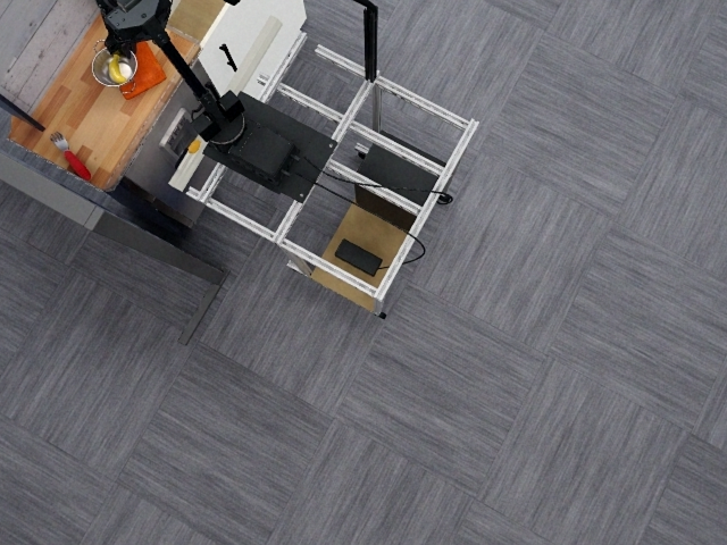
(1) what depth is the silver wok at pixel (100, 70) at
Solution: 1.23 meters
(2) Based on this photo, what's the distance between the fork at pixel (69, 156) and the silver wok at pixel (100, 70)?
Solution: 0.20 meters
(3) The point at (679, 330): how much farther than the point at (198, 91)?
Solution: 0.73 meters
(4) Tell me how far it is between the point at (508, 224) and the point at (571, 277).
Solution: 0.27 meters
(5) How much farther off is the point at (571, 277) than the fork at pixel (69, 156)?
Solution: 0.56 meters
(6) What depth does the camera see the point at (252, 80) at?
Solution: 1.76 meters
